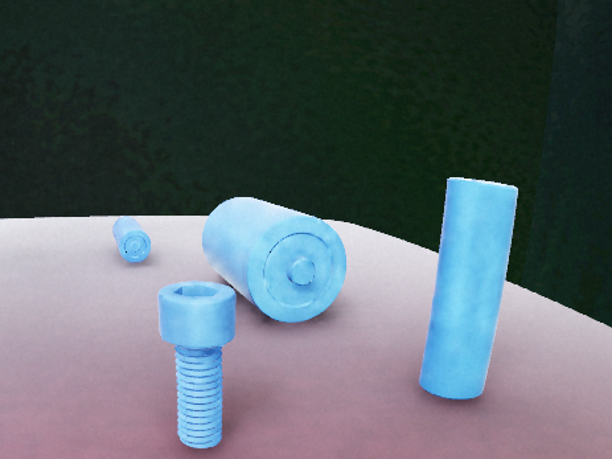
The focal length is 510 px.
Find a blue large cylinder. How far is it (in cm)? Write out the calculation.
Pixel: (284, 258)
Opposite edges: (256, 306), (288, 209)
Span in pixels = sqrt((288 - 256)**2 + (306 - 209)**2) = 102 px
Actual span ~ 3.1 cm
Distance = focal length * actual span / span in pixels = 510 * 3.1 / 102 = 15.5 cm
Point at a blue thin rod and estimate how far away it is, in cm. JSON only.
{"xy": [134, 248], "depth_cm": 21.6}
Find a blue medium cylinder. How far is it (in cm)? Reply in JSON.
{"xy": [476, 255], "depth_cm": 10.0}
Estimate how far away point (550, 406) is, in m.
0.108
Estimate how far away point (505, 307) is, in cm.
19.0
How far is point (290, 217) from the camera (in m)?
0.146
